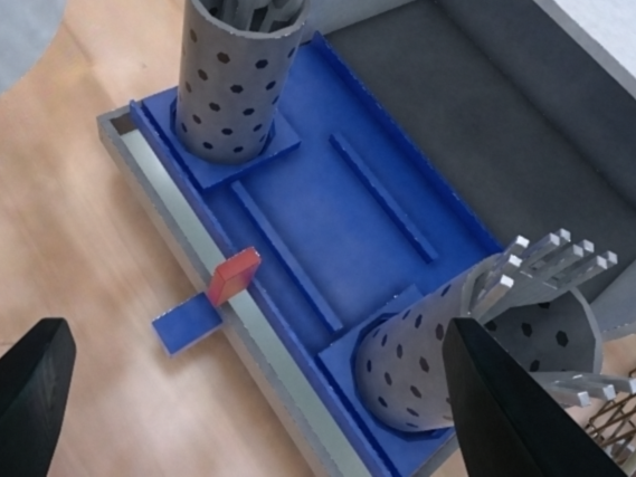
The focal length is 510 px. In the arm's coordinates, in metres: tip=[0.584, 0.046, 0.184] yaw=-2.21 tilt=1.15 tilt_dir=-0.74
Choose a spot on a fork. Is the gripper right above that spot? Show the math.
Fork: pixel (525, 293)
Going straight down, the gripper lands at: (187, 427)
Gap right in the picture ≈ 0.116 m
Gap up in the picture ≈ 0.039 m
Picture right, in the arm's axes = (cos(yaw), sin(yaw)) = (cos(-2.21), sin(-2.21)) = (-0.597, -0.803)
Picture up, in the arm's axes = (-sin(yaw), cos(yaw)) = (0.803, -0.597)
Move = gap right * picture right + gap up * picture up = 0.116 * (-0.597, -0.803) + 0.039 * (0.803, -0.597) = (-0.038, -0.116) m
Target = tip + move = (0.584, 0.046) + (-0.038, -0.116) = (0.546, -0.070) m
Length of the move = sqrt((-0.038)^2 + (-0.116)^2) = 0.122 m
Lined up (within 0.02 m)? 0.122 >= 0.02, so no
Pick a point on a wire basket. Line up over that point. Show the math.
Wire basket: pixel (629, 466)
Going straight down, the gripper lands at: (187, 427)
Gap right in the picture ≈ 0.181 m
Gap up in the picture ≈ -0.020 m
Picture right, in the arm's axes = (cos(yaw), sin(yaw)) = (cos(-2.21), sin(-2.21)) = (-0.597, -0.803)
Picture up, in the arm's axes = (-sin(yaw), cos(yaw)) = (0.803, -0.597)
Move = gap right * picture right + gap up * picture up = 0.181 * (-0.597, -0.803) + (-0.020) * (0.803, -0.597) = (-0.124, -0.133) m
Target = tip + move = (0.584, 0.046) + (-0.124, -0.133) = (0.460, -0.087) m
Length of the move = sqrt((-0.124)^2 + (-0.133)^2) = 0.182 m
Lined up before moving (within 0.02 m)? 0.182 >= 0.02, so no
